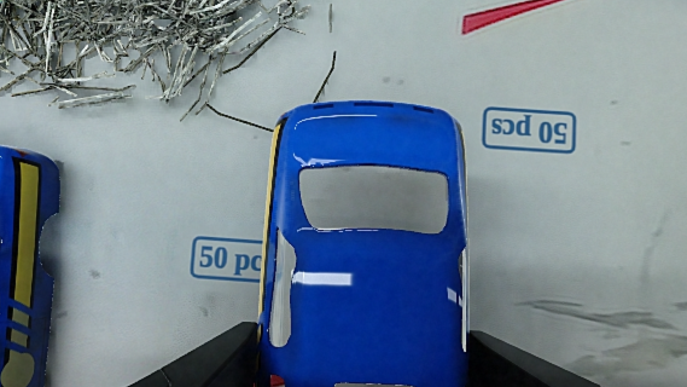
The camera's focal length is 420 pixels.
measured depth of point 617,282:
0.16 metres
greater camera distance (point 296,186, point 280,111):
point 280,111
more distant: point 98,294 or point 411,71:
point 411,71
